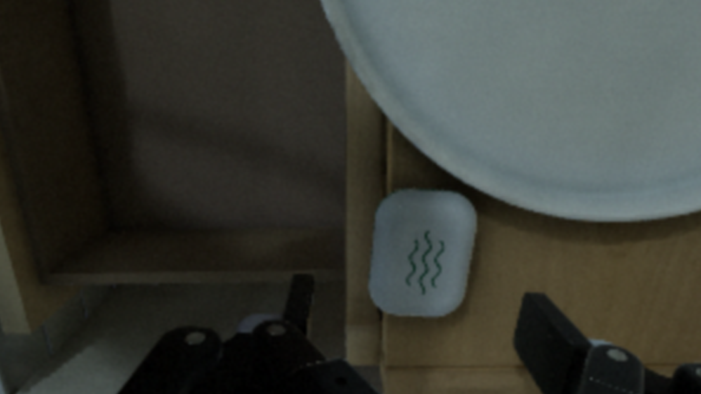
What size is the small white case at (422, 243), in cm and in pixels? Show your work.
Real span ≈ 5.7 cm
Edge pixels: (416, 315), (428, 188)
Span in the image = √((428 − 416)² + (315 − 188)²) = 128 px
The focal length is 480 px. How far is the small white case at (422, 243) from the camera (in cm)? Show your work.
Distance = focal length × real span / span in the image = 480 × 5.7 / 128 = 21.4 cm
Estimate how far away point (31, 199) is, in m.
0.301
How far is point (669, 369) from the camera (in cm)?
25.1
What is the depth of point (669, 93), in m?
0.195
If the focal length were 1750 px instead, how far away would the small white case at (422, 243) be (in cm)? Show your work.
Distance = focal length × real span / span in the image = 1750 × 5.7 / 128 = 77.9 cm
